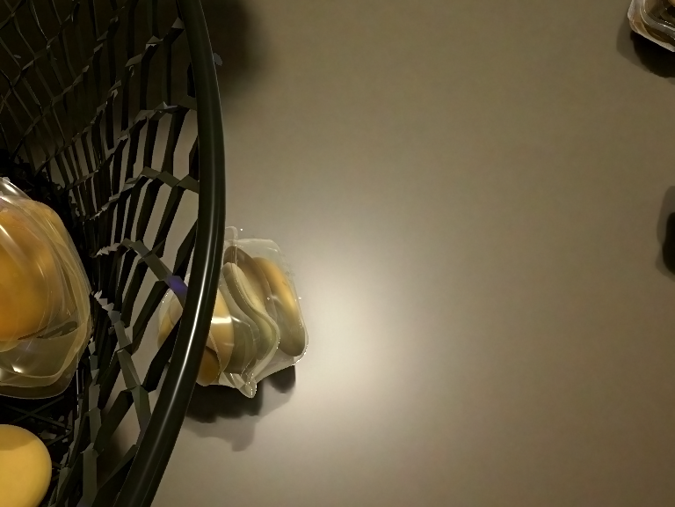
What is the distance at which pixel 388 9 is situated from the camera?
0.796ft

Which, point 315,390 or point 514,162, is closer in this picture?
point 315,390

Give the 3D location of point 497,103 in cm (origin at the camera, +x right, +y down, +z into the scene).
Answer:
(5.7, -5.4, 22.6)

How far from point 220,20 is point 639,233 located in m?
0.162

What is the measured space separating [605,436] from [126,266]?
0.454 ft

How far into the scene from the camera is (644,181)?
21.7cm

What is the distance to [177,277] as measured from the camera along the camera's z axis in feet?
0.212

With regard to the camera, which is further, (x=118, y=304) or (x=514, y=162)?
(x=514, y=162)

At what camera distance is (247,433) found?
0.510 ft

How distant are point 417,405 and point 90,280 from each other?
3.57 inches

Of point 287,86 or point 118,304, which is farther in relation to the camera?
point 287,86

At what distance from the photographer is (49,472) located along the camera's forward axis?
0.139m

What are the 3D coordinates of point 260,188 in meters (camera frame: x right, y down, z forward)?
(-0.024, -0.020, 0.192)

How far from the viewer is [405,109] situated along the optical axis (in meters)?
0.218

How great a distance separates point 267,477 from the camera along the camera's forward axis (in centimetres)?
15.1

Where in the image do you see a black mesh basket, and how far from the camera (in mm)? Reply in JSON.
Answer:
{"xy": [106, 321], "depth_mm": 92}

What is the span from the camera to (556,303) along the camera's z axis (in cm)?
18.7

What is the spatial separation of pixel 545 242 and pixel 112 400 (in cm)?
13.4
